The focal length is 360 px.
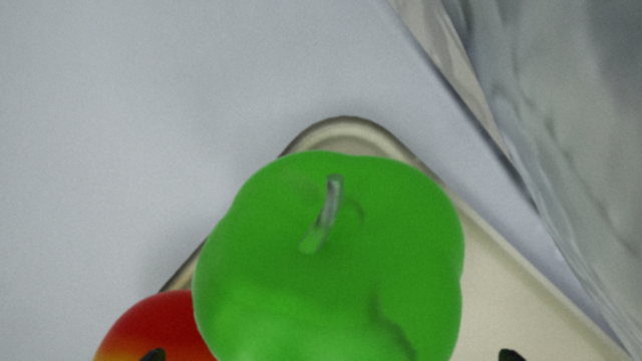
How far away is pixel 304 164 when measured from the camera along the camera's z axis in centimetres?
12.1

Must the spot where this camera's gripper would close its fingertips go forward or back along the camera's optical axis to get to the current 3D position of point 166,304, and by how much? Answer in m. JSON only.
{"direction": "forward", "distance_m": 0.033}

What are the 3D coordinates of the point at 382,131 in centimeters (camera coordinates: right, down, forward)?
(2.3, -1.8, 13.4)

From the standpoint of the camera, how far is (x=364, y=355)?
0.079 meters

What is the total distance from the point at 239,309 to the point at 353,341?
0.094 feet

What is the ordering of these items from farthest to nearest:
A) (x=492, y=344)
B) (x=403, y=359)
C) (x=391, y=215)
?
1. (x=492, y=344)
2. (x=391, y=215)
3. (x=403, y=359)

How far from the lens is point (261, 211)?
0.359ft

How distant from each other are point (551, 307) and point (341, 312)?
0.467 feet

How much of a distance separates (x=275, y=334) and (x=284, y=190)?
0.149 ft

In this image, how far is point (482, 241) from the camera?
160 mm

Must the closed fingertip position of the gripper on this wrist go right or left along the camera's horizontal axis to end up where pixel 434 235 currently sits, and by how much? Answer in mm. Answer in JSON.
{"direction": "right", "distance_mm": 27}

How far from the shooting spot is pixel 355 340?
0.079 m

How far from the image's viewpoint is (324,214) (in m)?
0.098

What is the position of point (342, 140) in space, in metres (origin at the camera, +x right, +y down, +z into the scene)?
(0.009, -0.016, 0.145)

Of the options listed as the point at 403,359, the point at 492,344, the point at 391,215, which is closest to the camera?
the point at 403,359

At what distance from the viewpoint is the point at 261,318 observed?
0.086 meters

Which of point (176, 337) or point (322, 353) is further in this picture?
point (176, 337)

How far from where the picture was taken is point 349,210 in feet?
0.364

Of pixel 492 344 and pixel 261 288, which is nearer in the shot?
pixel 261 288

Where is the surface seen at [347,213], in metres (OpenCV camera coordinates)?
(0.008, 0.010, 0.111)

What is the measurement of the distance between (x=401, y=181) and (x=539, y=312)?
0.123 meters

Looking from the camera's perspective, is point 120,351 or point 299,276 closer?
point 299,276

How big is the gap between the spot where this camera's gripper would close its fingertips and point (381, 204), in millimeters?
40

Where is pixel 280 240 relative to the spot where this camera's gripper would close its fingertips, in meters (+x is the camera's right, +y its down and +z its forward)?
(-0.015, -0.026, 0.006)

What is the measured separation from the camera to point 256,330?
0.086 m

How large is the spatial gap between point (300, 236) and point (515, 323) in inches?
5.28
